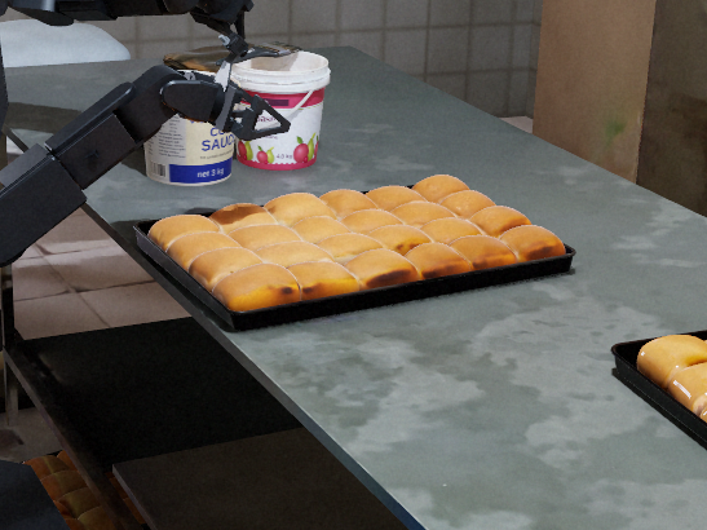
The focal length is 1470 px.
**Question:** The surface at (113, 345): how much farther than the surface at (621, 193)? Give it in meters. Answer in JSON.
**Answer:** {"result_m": 0.8}

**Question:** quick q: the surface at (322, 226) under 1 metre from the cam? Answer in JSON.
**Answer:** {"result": false}

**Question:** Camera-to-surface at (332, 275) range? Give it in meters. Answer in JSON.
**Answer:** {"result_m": 2.1}

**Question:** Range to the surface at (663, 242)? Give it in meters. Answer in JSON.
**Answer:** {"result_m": 2.4}

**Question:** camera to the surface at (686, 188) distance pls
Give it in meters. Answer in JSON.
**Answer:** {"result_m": 3.5}

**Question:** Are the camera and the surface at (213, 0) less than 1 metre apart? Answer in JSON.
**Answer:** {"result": false}

